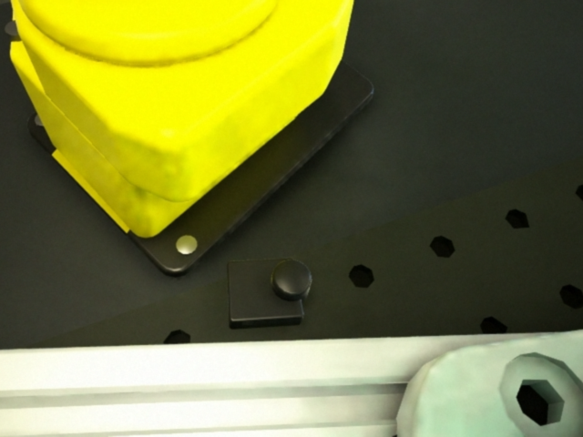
Pixel (423, 329) has a depth from the camera of 14.0 centimeters.
Comparing pixel (161, 211) with pixel (174, 352), the nearer to the camera is pixel (174, 352).
The nearer to the camera, of pixel (354, 18) and pixel (132, 426), is pixel (132, 426).
Pixel (459, 217) lies at a distance from pixel (174, 352) of about 9.3 centimeters.
The range from the camera to pixel (459, 217) is 15.9 centimeters.
